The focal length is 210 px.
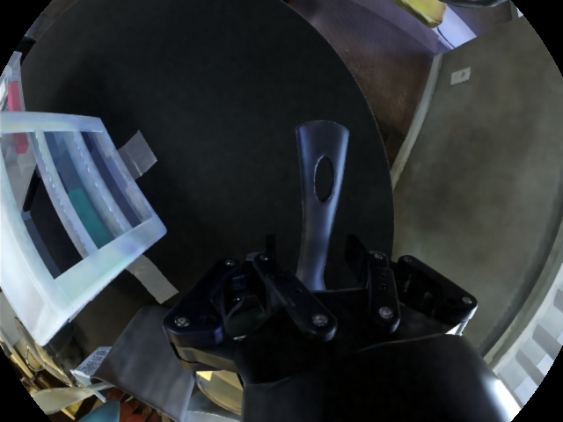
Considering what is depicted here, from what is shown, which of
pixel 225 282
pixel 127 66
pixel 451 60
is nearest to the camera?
pixel 225 282

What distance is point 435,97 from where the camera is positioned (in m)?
0.766

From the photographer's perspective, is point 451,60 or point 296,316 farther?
point 451,60

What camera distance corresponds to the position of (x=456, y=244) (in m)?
0.468

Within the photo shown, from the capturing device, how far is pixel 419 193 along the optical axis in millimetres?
720

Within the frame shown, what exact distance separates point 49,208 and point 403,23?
1.541 meters

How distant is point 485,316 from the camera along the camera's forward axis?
0.942ft

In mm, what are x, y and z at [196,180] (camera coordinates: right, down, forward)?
(-94, -34, 223)

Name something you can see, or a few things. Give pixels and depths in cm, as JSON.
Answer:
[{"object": "frying pan", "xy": [312, 251], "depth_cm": 15.1}]

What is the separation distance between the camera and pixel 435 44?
761mm

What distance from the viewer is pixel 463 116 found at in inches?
21.79

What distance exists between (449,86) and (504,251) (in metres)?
0.795

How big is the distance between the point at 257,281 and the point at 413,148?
40.47 inches

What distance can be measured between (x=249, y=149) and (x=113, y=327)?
16.79 inches

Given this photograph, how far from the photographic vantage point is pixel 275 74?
0.642 ft

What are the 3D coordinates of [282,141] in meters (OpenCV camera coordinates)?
(0.001, -0.072, 0.215)

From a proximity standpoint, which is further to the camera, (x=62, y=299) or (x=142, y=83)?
(x=142, y=83)

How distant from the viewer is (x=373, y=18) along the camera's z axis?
74.5 cm
